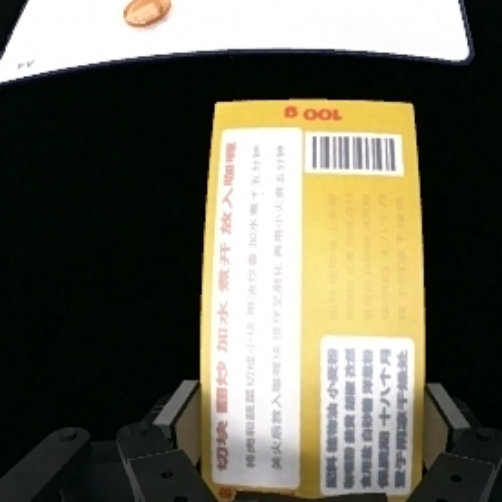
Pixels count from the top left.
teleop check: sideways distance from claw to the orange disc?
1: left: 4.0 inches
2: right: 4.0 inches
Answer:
1
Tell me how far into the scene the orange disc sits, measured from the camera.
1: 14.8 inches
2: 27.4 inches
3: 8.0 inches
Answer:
3
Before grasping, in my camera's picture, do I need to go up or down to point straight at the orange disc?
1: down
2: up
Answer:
2
